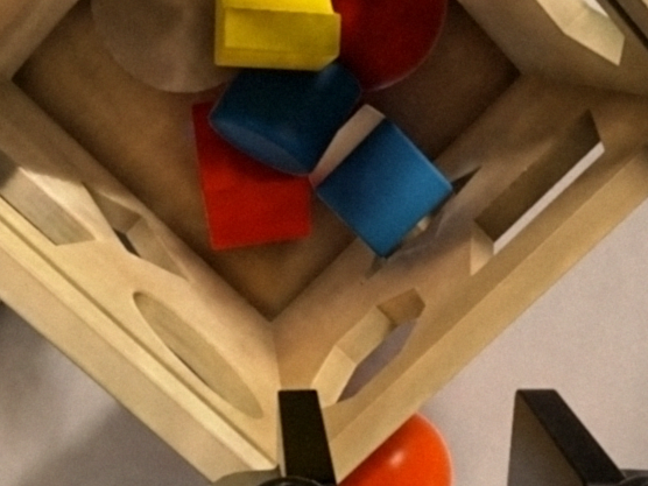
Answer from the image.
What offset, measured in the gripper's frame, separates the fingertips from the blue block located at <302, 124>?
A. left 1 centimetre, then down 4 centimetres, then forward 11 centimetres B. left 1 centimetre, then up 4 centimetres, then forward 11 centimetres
B. left 1 centimetre, then up 4 centimetres, then forward 11 centimetres
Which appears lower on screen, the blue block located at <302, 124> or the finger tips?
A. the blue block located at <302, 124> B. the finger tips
B. the finger tips
